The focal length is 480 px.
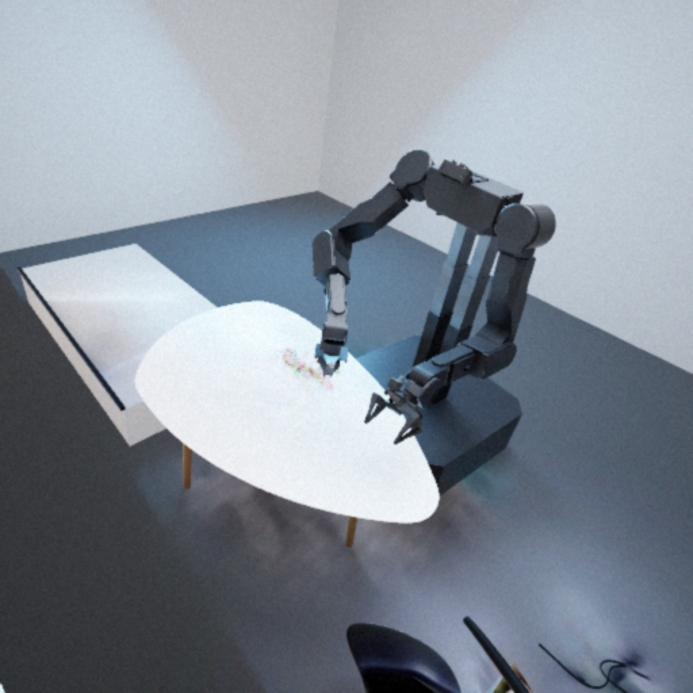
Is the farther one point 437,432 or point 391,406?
point 437,432

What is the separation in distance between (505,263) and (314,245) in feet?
1.998

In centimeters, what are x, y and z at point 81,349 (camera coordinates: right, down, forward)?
(-103.7, 1.3, 186.6)

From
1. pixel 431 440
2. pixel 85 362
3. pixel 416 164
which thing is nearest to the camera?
pixel 416 164

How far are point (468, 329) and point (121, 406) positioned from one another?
4.110 feet

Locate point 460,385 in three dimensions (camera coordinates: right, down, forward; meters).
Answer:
(0.475, 0.160, 1.978)

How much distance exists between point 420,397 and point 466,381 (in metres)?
0.887

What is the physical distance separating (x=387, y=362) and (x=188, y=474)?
90.2 centimetres

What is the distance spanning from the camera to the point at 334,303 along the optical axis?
1.436 meters

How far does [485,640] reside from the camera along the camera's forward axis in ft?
3.246

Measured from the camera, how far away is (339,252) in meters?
1.553

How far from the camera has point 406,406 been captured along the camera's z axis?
1168 mm

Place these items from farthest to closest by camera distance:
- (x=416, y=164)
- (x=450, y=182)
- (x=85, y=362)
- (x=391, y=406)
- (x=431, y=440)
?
(x=85, y=362)
(x=431, y=440)
(x=416, y=164)
(x=450, y=182)
(x=391, y=406)

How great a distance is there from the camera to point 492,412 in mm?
1870

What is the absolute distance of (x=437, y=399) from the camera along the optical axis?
186.1 cm

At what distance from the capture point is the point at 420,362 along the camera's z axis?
1.846m

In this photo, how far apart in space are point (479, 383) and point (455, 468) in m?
0.444

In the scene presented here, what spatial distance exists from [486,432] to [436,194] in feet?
2.926

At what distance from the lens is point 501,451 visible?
1.996m

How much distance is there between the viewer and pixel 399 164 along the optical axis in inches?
58.11

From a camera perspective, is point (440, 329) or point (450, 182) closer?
point (450, 182)

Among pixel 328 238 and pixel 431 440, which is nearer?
pixel 328 238

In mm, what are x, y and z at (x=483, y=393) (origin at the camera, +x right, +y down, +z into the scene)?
(565, 192, 1957)
